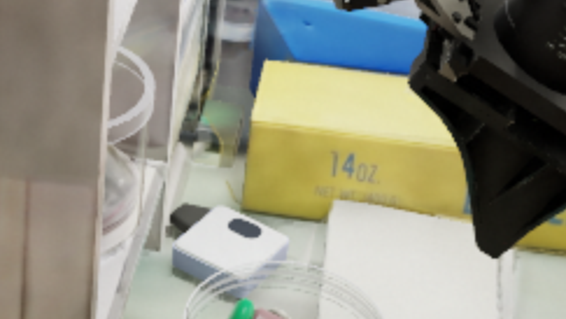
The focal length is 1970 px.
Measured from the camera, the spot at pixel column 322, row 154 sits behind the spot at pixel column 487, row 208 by 23.3 cm.
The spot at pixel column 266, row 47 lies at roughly 128.6 cm from the camera.
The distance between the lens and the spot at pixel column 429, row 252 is 117.8 cm.
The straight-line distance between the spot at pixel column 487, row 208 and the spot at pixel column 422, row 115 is 24.8 cm.
